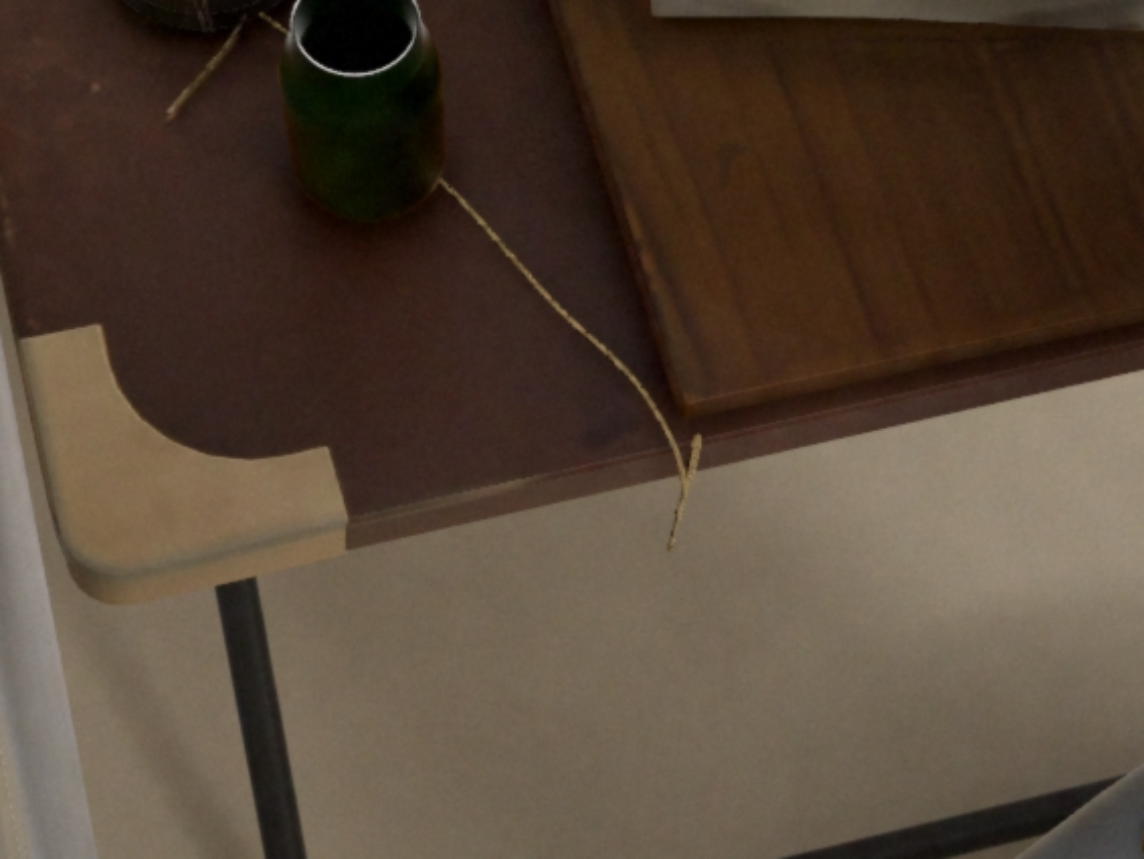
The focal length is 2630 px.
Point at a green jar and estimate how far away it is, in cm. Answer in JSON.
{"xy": [354, 23], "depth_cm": 77.6}
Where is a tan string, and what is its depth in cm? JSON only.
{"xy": [696, 447], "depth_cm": 76.2}
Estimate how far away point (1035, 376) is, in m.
0.786
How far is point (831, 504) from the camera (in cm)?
155.2
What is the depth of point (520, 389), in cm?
77.0
